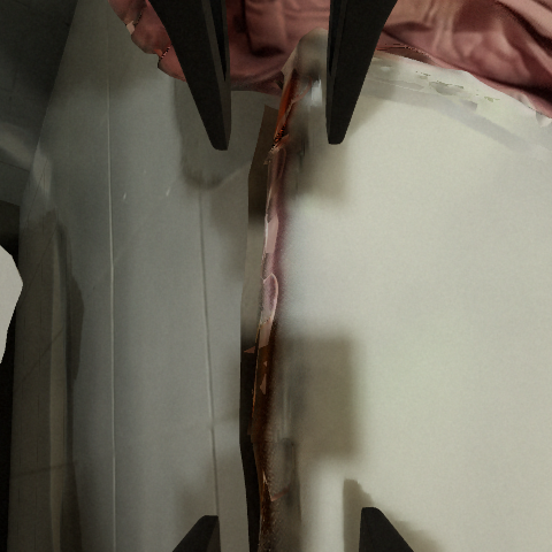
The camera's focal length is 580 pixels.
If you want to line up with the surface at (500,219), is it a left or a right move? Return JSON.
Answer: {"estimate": "right"}
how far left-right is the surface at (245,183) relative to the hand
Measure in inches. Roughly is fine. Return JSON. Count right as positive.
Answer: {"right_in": -1}
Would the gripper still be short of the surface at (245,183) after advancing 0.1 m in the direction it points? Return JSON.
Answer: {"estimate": true}
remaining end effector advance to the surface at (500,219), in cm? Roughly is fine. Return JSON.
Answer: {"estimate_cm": 9}
